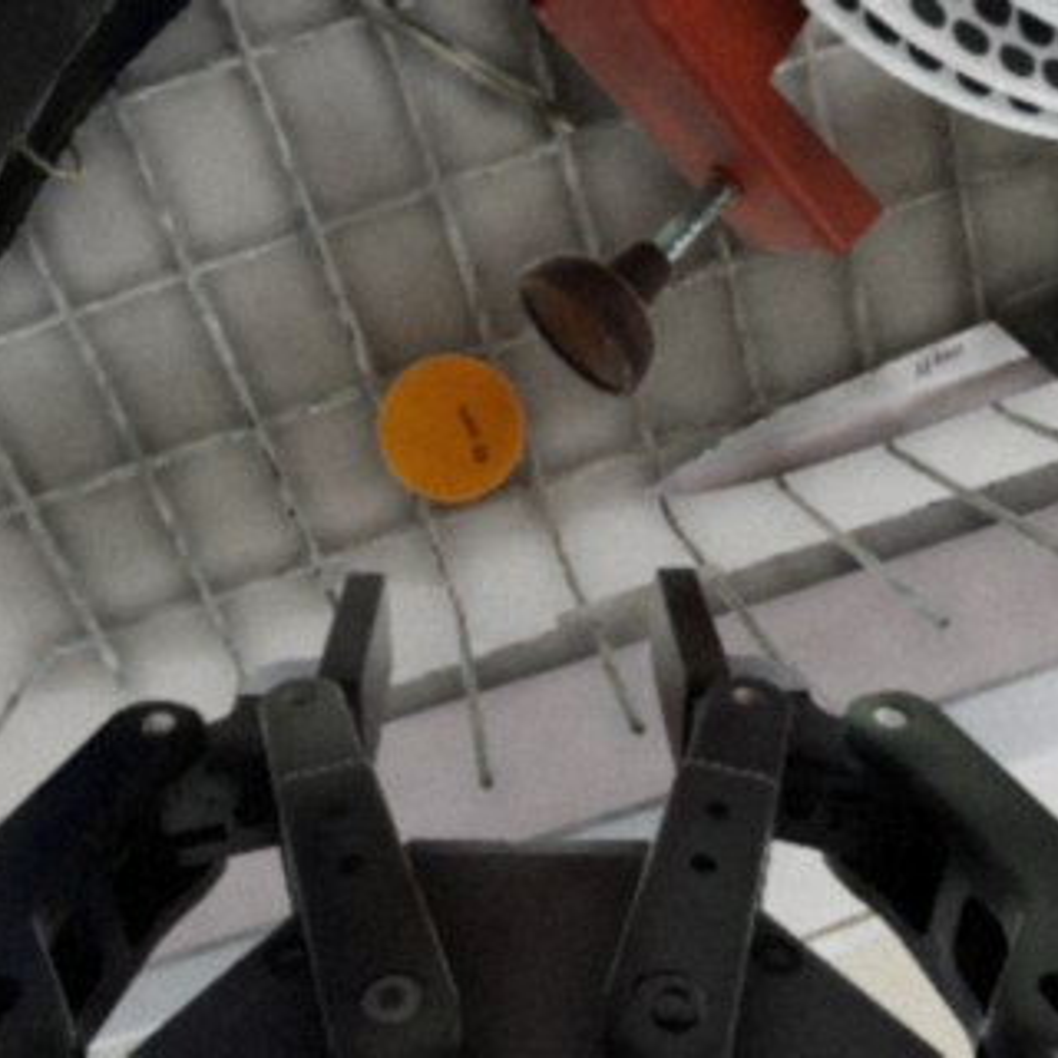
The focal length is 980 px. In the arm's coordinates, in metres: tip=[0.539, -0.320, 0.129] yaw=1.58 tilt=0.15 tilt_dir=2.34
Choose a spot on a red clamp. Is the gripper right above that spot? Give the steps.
Red clamp: pixel (808, 193)
Spot straight below the gripper: (485, 488)
Error right in the image ≈ 0.067 m
Error up in the image ≈ 0.075 m
Image right, in the arm's axes = (cos(yaw), sin(yaw)) = (cos(1.58), sin(1.58)) = (-0.009, 1.000)
Image up, in the arm's axes = (-sin(yaw), cos(yaw)) = (-1.000, -0.009)
Move = error right × image right + error up × image up = 0.067 × (-0.009, 1.000) + 0.075 × (-1.000, -0.009) = (-0.076, 0.066) m
Goal = tip + move = (0.539, -0.320) + (-0.076, 0.066) = (0.463, -0.254) m
Distance to move = √((-0.076)² + 0.066²) = 0.101 m
Lined up (within 0.02 m)? 0.101 ≥ 0.02, so no
